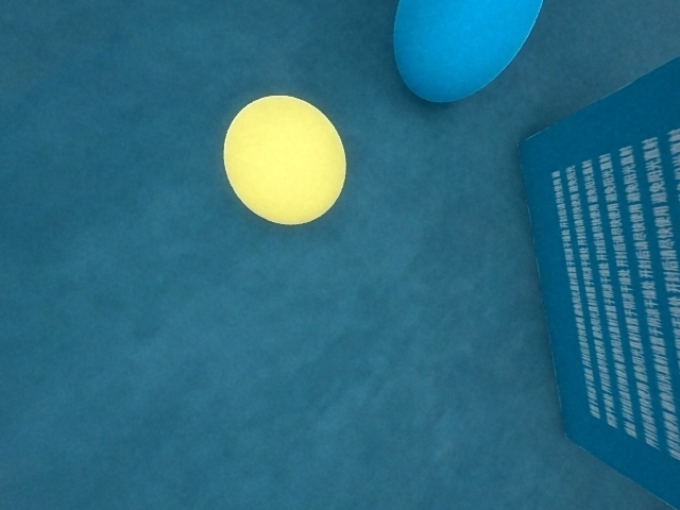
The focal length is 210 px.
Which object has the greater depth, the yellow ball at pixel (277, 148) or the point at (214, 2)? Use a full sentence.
From the camera's viewpoint, the farther of the yellow ball at pixel (277, 148) and the point at (214, 2) is the point at (214, 2).

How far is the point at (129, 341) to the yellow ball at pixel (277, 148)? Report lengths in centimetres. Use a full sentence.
The direct distance between the point at (129, 341) and the yellow ball at pixel (277, 148) works out to 11.0 cm.

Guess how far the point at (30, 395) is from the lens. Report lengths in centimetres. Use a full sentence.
The distance from the camera to the point at (30, 395) is 8.8 cm.

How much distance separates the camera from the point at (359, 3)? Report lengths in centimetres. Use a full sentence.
Relative to the camera, the point at (359, 3) sits at a depth of 12.4 cm.

